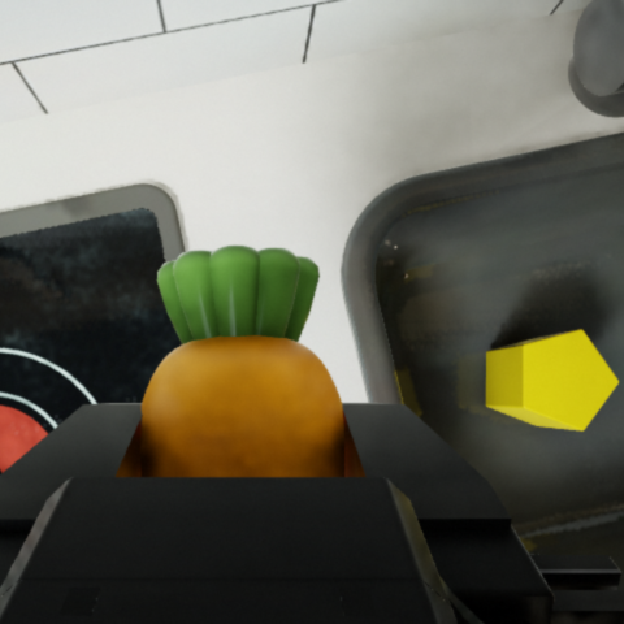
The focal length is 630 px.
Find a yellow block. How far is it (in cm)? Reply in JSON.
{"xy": [560, 385], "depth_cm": 24.9}
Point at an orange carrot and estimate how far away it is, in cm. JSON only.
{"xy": [245, 339], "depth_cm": 10.7}
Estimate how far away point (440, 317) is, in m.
0.291
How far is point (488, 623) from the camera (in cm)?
6.9
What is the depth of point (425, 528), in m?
0.079
